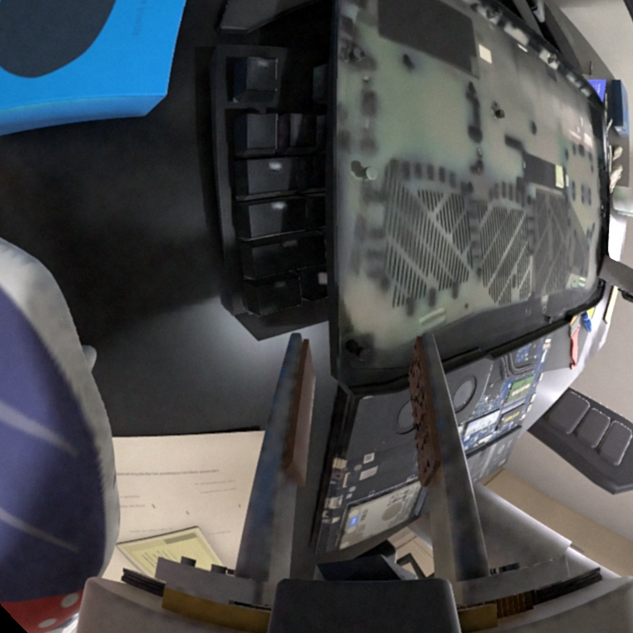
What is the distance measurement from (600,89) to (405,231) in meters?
0.373

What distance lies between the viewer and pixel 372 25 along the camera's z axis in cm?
11.7

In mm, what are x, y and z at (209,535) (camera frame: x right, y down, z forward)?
(-89, 173, 216)

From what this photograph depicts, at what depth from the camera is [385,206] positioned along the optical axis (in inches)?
5.63

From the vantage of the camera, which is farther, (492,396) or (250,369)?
(492,396)

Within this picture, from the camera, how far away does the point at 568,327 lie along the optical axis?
436 millimetres

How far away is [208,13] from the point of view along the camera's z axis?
11.3 centimetres

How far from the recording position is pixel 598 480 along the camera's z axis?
88.1 cm

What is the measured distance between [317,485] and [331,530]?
2.39 inches

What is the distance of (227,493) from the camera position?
21.1 centimetres

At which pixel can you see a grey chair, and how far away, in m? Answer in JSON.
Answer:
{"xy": [566, 431], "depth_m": 1.102}

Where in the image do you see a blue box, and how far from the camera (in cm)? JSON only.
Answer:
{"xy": [104, 29], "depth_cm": 7.2}

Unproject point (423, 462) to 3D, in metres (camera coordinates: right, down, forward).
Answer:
(0.032, 0.047, 0.095)

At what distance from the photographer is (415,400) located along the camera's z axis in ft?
0.371

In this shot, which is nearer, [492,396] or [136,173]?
[136,173]

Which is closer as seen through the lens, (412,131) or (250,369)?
(412,131)

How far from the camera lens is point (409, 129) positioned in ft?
0.456

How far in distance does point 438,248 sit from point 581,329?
1.822ft
